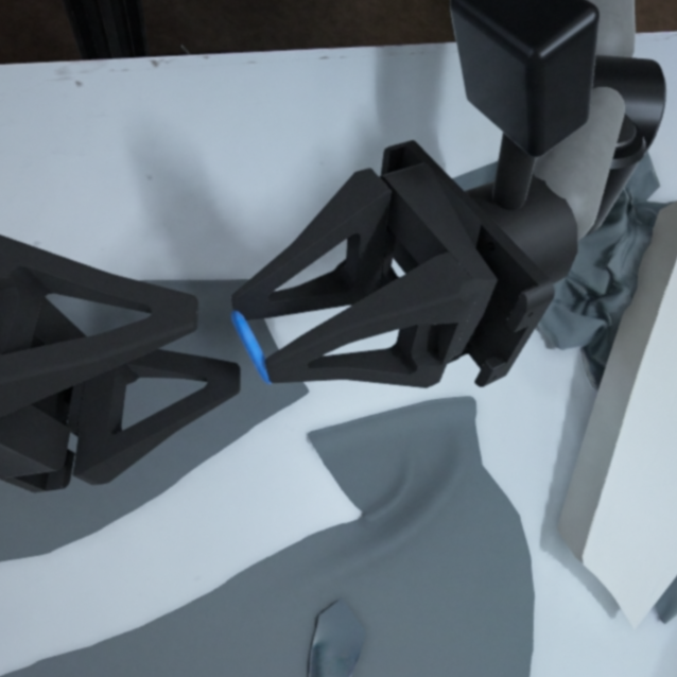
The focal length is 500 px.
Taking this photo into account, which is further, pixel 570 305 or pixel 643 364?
pixel 570 305

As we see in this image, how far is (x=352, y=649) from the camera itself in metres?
0.372

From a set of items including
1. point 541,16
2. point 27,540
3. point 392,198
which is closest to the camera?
point 541,16

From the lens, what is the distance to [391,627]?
0.386 meters

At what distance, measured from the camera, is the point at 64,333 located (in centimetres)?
22.7

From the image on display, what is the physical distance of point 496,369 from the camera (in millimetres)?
212

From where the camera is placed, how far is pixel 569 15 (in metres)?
0.132

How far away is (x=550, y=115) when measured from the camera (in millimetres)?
151

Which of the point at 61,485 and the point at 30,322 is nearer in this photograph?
the point at 30,322

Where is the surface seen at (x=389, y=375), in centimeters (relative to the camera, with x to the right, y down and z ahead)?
(2.2, 1.6, 21.1)

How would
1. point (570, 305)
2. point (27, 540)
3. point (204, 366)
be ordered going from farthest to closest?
point (570, 305) → point (27, 540) → point (204, 366)

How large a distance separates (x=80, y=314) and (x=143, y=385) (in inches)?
2.63

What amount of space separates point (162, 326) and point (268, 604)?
0.909 ft

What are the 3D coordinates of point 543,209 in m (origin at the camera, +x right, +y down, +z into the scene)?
(0.088, -0.055, 0.212)

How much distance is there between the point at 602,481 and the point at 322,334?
1.126 ft

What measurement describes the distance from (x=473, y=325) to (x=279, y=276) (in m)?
0.080

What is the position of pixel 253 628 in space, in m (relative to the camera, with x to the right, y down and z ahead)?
(-0.063, 0.214, 0.360)

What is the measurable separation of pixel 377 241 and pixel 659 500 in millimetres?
388

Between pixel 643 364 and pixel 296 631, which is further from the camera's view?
pixel 643 364

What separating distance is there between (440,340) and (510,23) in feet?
0.354

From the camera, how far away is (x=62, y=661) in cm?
32.8

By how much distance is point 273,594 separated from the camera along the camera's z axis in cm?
36.6

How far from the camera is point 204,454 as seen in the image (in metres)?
0.371
